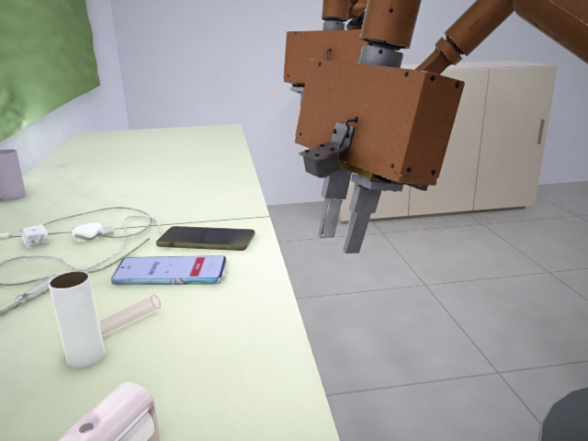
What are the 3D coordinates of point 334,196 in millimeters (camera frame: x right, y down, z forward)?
(39, -23, 470)

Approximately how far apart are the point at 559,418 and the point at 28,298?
98.5 cm

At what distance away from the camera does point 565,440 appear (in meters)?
0.927

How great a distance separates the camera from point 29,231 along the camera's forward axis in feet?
2.834

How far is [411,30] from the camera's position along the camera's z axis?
0.405m

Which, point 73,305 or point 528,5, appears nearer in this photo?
point 528,5

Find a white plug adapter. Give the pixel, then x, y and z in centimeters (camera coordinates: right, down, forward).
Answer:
(40, 236), at (-44.4, 2.8, 86.3)

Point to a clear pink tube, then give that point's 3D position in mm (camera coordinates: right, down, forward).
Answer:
(148, 305), at (-189, 110, 637)

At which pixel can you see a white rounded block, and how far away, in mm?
(80,236), 869 mm

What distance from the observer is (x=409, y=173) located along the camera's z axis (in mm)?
376

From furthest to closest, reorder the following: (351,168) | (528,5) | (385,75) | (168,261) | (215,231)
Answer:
1. (215,231)
2. (168,261)
3. (351,168)
4. (385,75)
5. (528,5)

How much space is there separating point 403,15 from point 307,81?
0.381 ft

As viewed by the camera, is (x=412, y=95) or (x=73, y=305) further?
(x=73, y=305)

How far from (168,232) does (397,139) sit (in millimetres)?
599

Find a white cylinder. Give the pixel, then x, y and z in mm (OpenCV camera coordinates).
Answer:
(68, 307), at (-239, 92, 522)

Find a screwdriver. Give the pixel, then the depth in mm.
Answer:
(43, 285), 708 mm

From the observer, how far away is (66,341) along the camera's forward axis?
53.9cm

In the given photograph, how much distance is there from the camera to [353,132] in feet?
1.367

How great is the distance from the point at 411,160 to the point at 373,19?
12.4cm

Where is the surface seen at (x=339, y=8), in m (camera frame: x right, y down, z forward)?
(0.073, -0.338, 0.784)

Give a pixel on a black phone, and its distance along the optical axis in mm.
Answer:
[204,241], 845 mm

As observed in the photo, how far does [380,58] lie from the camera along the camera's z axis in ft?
1.333

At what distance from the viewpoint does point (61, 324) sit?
1.747ft
